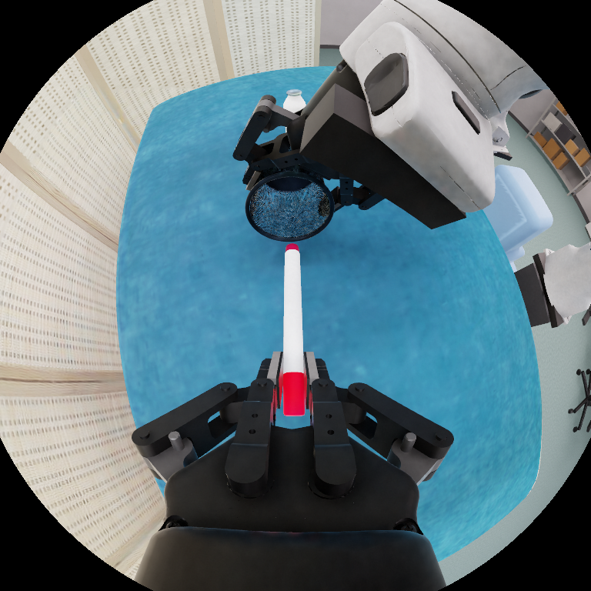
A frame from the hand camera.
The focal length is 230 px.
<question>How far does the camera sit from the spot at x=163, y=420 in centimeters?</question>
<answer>7.4</answer>
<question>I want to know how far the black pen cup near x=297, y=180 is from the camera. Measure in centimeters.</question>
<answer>28.1</answer>
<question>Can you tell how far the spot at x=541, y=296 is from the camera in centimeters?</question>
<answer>28.6</answer>
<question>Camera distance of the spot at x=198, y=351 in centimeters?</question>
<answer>27.3</answer>
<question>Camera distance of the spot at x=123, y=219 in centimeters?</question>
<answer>33.8</answer>
